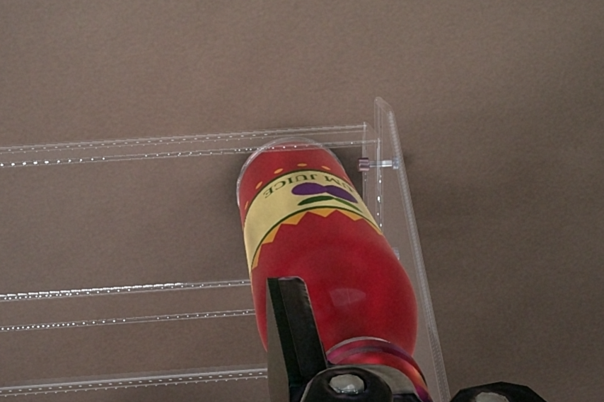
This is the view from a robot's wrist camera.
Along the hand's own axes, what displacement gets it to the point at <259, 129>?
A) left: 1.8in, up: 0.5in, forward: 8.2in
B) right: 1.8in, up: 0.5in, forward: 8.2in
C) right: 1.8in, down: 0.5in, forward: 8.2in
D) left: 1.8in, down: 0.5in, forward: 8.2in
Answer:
C
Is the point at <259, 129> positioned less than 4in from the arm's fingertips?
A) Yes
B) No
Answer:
B
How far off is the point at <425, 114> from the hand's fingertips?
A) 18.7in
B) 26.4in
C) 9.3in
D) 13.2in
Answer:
C
